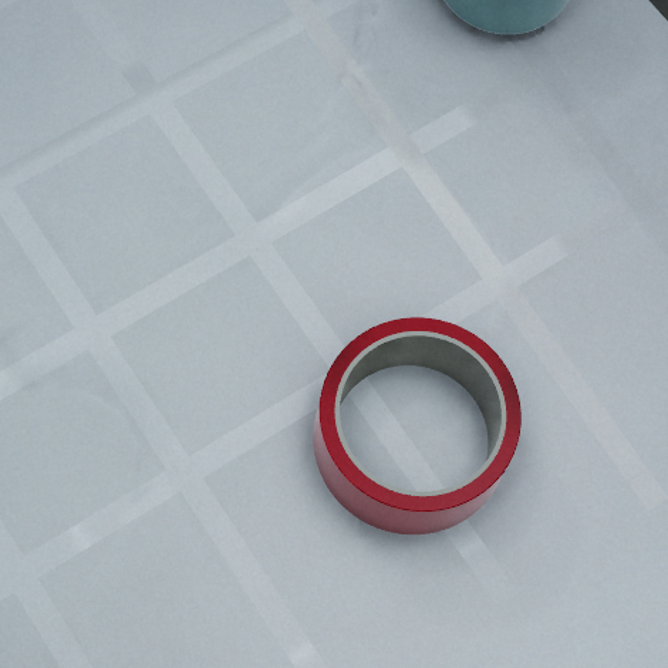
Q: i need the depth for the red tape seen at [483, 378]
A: Its depth is about 1096 mm.
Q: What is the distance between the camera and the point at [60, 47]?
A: The point at [60, 47] sits about 1173 mm away.
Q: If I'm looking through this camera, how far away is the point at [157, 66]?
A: It's about 1173 mm away.
